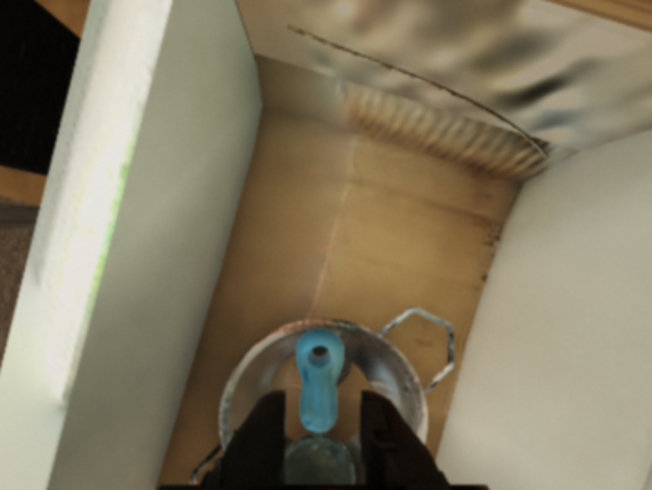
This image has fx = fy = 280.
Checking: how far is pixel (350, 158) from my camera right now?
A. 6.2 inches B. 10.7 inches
A
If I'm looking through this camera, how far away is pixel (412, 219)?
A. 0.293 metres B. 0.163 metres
B
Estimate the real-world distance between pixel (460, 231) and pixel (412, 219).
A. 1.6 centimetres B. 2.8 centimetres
B
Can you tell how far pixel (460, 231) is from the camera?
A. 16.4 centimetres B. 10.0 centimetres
A
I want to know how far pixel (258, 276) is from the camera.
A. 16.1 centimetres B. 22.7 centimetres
A
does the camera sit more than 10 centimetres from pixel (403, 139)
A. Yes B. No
A
